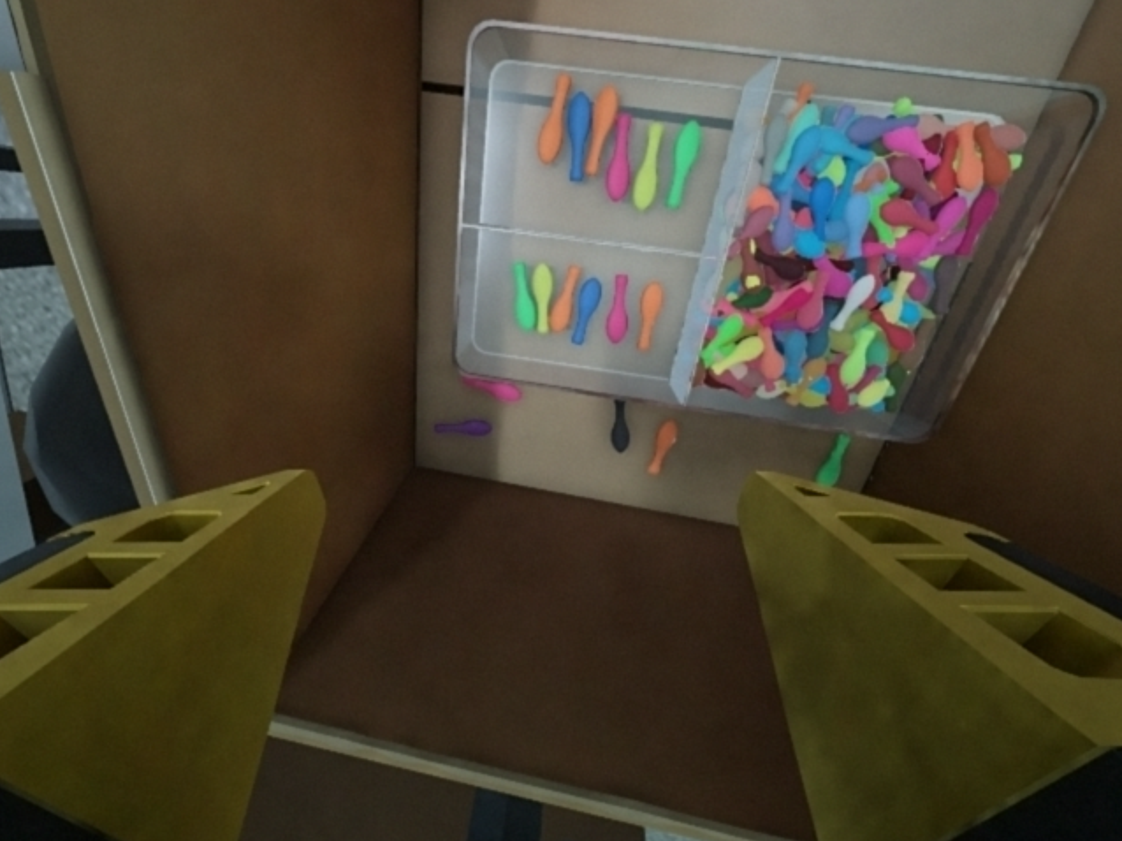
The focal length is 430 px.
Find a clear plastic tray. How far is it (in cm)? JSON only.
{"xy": [547, 213], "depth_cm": 28.6}
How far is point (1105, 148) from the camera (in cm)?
21.3
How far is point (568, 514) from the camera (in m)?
0.344
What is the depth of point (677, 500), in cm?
36.1
